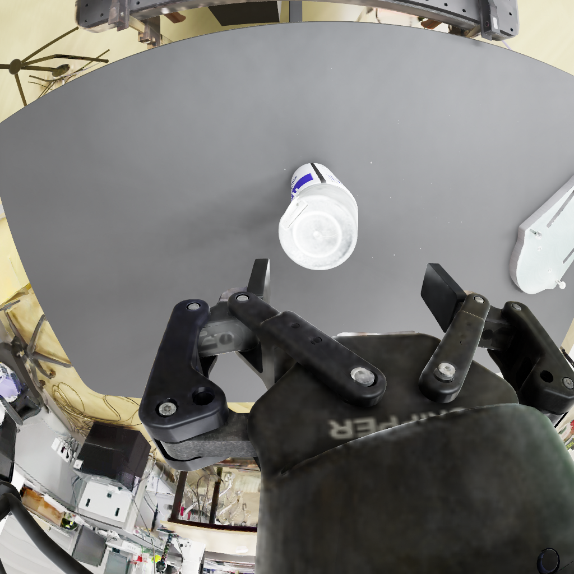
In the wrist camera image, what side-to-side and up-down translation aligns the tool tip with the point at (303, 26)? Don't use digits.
Left sixteen millimetres; up two hundred twenty-six millimetres
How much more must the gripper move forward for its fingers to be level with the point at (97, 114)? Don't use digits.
Two hundred sixty-four millimetres
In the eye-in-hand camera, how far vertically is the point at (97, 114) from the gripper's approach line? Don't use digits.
Up one hundred thirty-three millimetres
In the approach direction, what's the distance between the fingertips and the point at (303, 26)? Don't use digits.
Two hundred sixty-five millimetres
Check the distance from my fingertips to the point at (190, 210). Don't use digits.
Three hundred twenty-two millimetres
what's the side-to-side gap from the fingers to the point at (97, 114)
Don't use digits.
Left three hundred twenty-five millimetres
